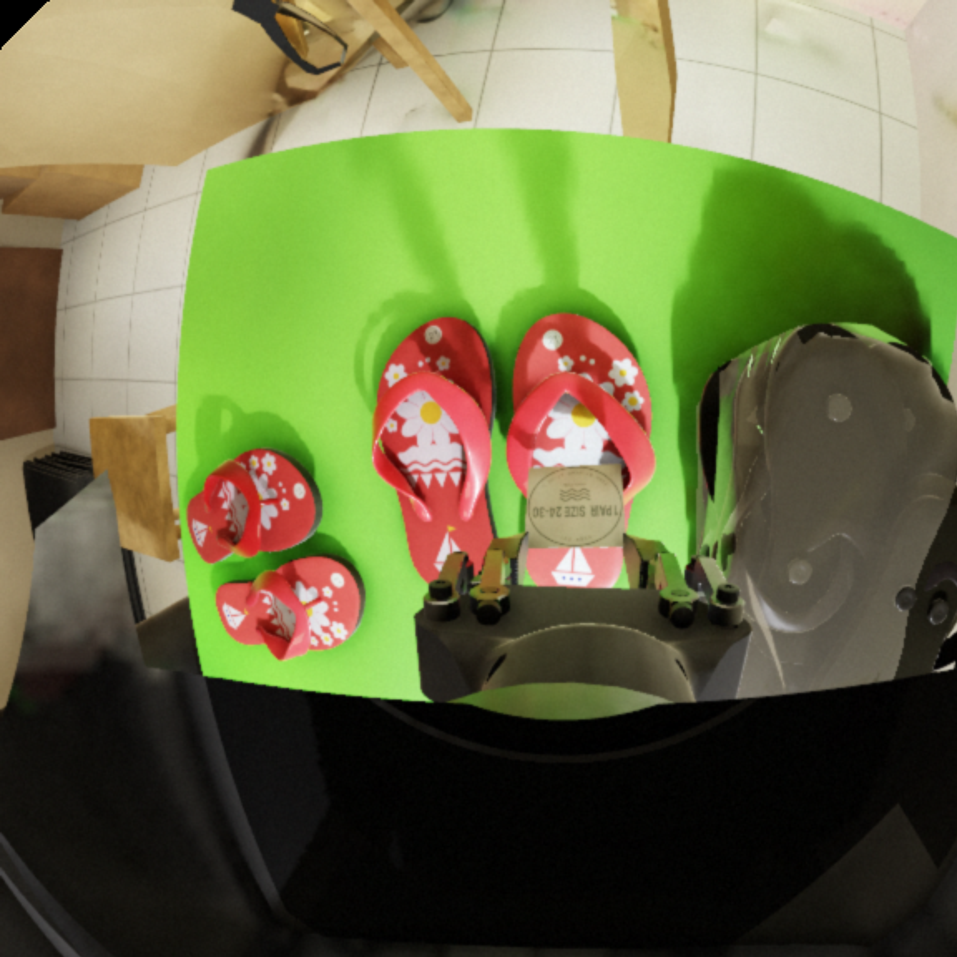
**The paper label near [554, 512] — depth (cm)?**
24.6 centimeters.

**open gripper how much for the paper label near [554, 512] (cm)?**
4.9 centimeters.

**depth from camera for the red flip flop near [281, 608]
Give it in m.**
0.362 meters.

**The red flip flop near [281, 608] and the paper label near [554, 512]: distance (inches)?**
10.0 inches.

